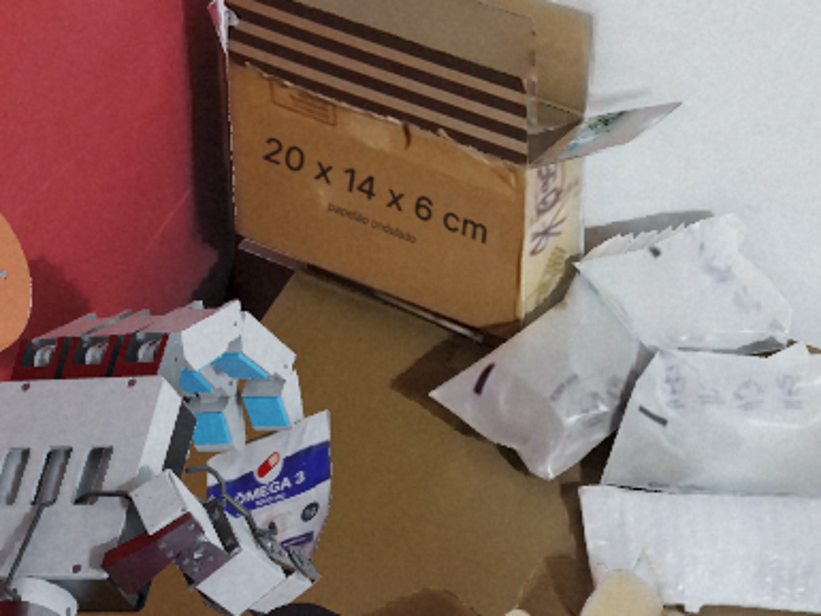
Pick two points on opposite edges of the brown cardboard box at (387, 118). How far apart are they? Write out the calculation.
Physical size ≈ 23.1 cm
Edges: (226, 53), (584, 198)
Apparent size = √((584 − 226)² + (198 − 53)²) = 386 px
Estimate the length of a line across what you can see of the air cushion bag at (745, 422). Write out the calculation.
Physical size ≈ 8.3 cm
Edges: (741, 356), (750, 496)
Apparent size = √((750 − 741)² + (496 − 356)²) = 140 px
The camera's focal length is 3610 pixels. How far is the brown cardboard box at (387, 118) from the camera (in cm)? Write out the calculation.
Depth = focal length × physical size / apparent size = 3610 × 23.1 / 386 = 216.0 cm
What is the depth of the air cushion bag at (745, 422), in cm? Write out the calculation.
Depth = focal length × physical size / apparent size = 3610 × 8.3 / 140 = 214.0 cm
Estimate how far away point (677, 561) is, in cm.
203.9
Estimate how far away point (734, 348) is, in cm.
209.7
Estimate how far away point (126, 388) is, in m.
1.795
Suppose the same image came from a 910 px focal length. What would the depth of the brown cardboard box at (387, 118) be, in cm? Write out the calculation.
Depth = focal length × physical size / apparent size = 910 × 23.1 / 386 = 54.5 cm
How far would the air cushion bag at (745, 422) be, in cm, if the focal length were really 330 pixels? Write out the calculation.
Depth = focal length × physical size / apparent size = 330 × 8.3 / 140 = 19.6 cm
